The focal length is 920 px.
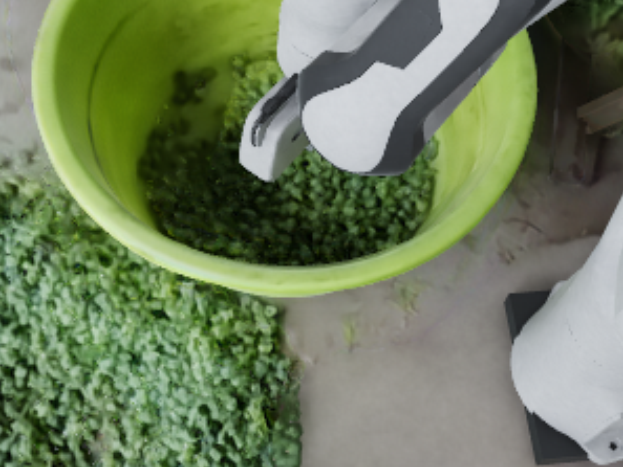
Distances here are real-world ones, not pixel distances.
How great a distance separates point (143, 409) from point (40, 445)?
94 mm

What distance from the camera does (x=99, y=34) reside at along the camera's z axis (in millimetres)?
925

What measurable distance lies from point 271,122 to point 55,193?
34.3 cm

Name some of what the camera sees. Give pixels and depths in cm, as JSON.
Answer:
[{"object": "lime green bucket", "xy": [147, 32], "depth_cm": 98.9}]

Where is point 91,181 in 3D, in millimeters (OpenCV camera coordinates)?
(-184, -44, 790)

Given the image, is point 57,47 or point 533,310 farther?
point 533,310

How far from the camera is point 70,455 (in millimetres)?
868

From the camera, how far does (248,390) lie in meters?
0.880

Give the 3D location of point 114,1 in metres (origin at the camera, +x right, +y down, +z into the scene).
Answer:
(-0.196, -0.233, 0.933)

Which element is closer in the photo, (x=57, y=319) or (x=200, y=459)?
(x=200, y=459)

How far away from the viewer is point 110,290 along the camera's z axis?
905 mm

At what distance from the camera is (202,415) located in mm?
859

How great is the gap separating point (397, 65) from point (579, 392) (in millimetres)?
402

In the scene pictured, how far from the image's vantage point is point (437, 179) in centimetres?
100.4

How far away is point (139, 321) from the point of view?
0.893 m

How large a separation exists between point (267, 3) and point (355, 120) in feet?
1.632

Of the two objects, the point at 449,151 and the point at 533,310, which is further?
the point at 449,151

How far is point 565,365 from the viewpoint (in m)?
0.808
